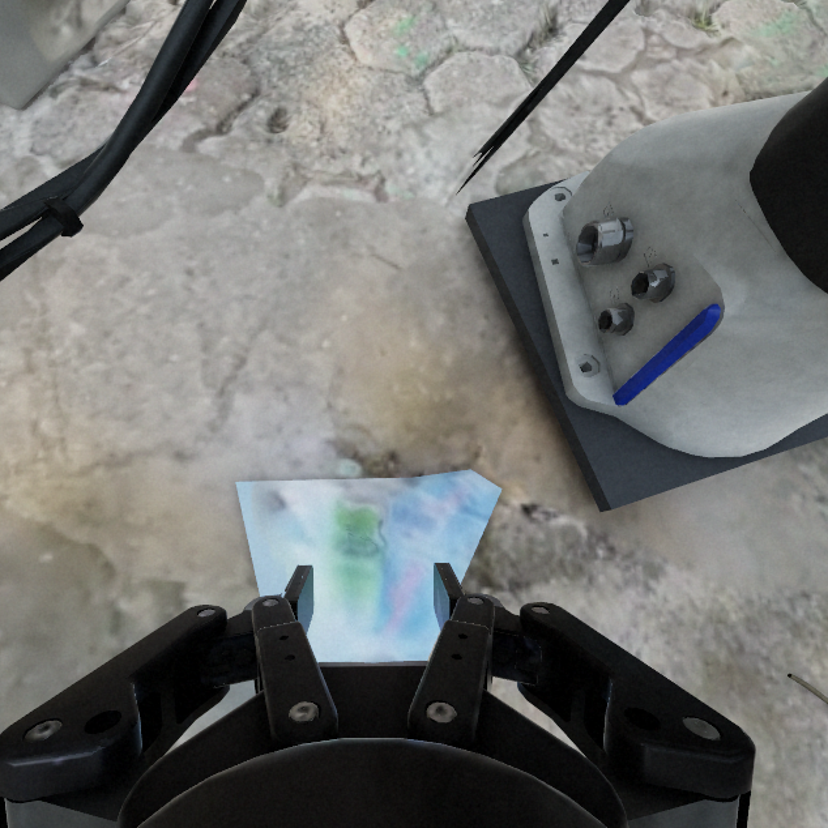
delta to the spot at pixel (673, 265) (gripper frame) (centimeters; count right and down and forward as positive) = [+14.4, -14.6, +3.0]
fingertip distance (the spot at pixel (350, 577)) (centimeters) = 7.4
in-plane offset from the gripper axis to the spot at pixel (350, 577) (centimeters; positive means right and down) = [-1.5, +2.5]
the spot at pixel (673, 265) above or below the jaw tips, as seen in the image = above
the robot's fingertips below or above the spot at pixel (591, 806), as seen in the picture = above
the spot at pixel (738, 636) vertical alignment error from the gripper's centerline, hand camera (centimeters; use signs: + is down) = +5.9
